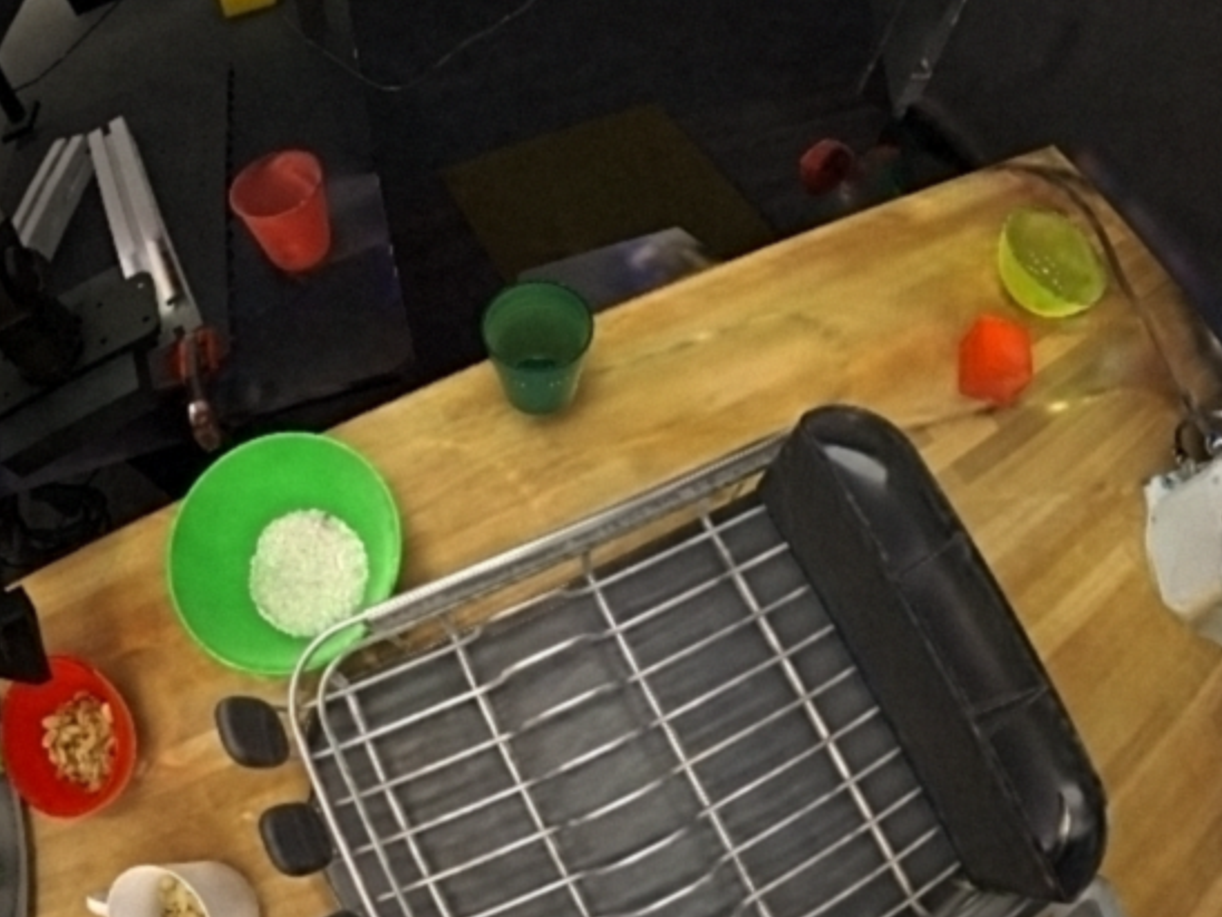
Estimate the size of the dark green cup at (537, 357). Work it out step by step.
Actual span ≈ 9.8 cm
Endpoints: (537, 278), (537, 414)
Apparent span = 414 - 278 = 136 px
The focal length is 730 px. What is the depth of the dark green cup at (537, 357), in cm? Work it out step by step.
Depth = focal length * actual span / apparent span = 730 * 9.8 / 136 = 52.6 cm
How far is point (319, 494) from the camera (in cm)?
48.2
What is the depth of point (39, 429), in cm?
45.3
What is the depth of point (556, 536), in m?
0.375
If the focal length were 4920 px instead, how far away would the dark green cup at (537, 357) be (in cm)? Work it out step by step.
Depth = focal length * actual span / apparent span = 4920 * 9.8 / 136 = 354.5 cm
